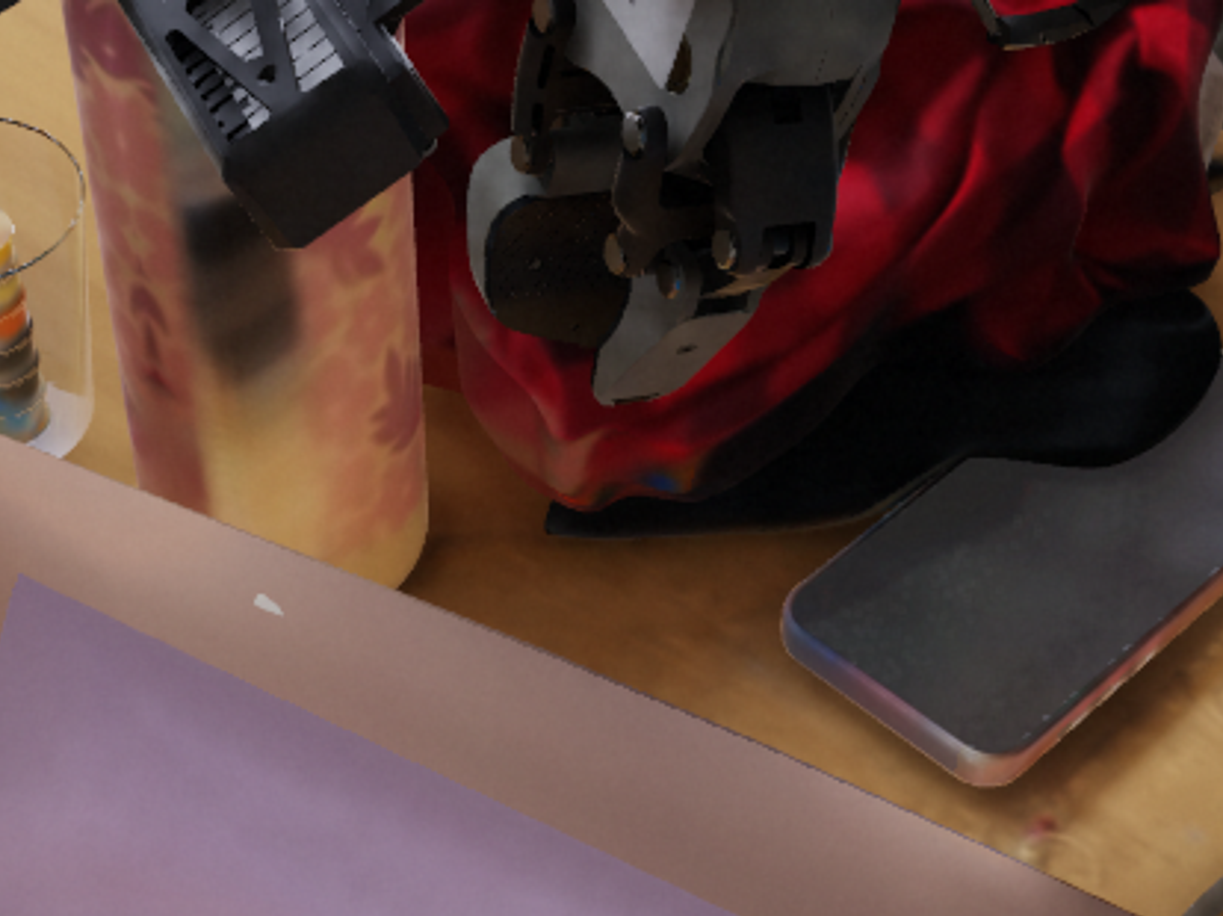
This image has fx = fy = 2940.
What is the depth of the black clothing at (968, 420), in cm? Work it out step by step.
True size ≈ 19.6 cm
Edge pixels: (544, 527), (1219, 358)
Size in the image = √((1219 - 544)² + (527 - 358)²) = 696 px
Depth = focal length · true size / size in the image = 2940 · 19.6 / 696 = 82.8 cm
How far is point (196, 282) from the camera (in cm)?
69.6
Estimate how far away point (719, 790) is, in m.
0.454
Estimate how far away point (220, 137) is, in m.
0.504
